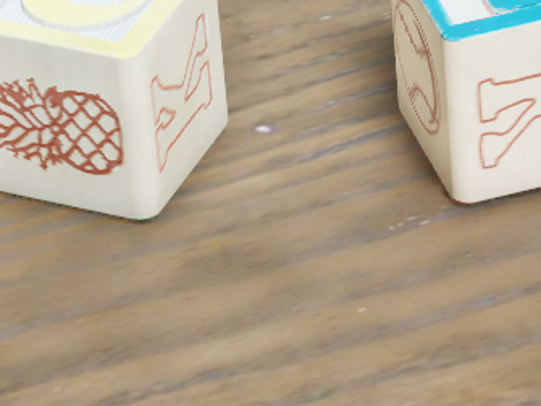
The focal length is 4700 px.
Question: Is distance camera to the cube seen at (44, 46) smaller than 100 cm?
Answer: yes

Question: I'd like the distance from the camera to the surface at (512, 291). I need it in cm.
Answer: 68.4 cm

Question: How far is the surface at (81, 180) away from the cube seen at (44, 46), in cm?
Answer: 2.4 cm

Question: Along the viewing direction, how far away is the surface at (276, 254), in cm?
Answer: 69.6 cm

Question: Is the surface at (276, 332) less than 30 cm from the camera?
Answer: no

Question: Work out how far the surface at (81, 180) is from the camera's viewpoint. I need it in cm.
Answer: 70.4 cm

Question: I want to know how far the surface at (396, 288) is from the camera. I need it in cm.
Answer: 68.7 cm

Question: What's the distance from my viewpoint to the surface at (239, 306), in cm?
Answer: 68.6 cm

